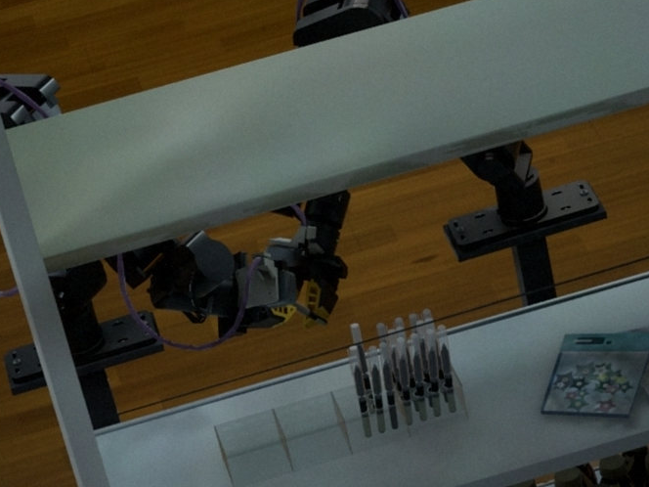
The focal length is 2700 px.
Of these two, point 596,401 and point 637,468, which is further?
point 637,468

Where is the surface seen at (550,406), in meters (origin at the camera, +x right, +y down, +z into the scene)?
(0.279, 0.201, 3.344)

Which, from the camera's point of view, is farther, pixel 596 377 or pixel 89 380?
pixel 89 380

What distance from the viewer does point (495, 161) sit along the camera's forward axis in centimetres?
355.8

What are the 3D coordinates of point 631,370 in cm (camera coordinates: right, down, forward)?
(38.2, 15.7, 336.6)

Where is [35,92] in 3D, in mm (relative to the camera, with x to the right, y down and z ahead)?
(-365, -191, 3405)

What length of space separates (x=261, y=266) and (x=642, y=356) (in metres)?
0.490

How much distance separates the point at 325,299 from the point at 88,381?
0.338 metres

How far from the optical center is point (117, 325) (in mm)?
3623

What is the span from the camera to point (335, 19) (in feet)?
11.414

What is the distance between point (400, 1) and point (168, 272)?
47.1 cm

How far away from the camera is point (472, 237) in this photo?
362.9 cm

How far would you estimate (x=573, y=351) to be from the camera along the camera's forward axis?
3.417m

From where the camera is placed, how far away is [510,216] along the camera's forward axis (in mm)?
3626

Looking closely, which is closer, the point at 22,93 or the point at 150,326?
the point at 22,93

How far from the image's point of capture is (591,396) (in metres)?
3.342

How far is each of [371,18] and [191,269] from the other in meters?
0.413

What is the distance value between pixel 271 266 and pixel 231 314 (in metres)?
0.098

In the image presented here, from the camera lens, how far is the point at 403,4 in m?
3.530

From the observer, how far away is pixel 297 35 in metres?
3.506

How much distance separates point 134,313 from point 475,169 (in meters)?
0.532
